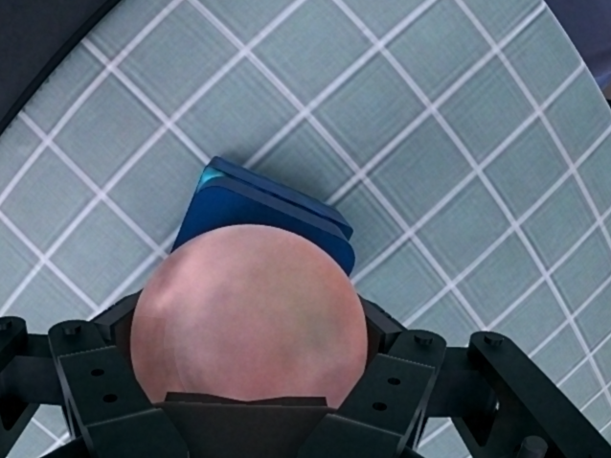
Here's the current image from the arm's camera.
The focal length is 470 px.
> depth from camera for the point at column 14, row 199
0.204 m
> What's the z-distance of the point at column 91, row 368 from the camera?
0.077 m
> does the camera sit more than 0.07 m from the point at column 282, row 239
yes
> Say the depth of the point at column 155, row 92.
0.200 m
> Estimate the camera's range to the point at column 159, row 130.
0.205 m
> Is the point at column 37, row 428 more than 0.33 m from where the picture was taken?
no
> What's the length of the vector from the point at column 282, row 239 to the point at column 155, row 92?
0.123 m
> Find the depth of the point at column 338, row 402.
0.107 m
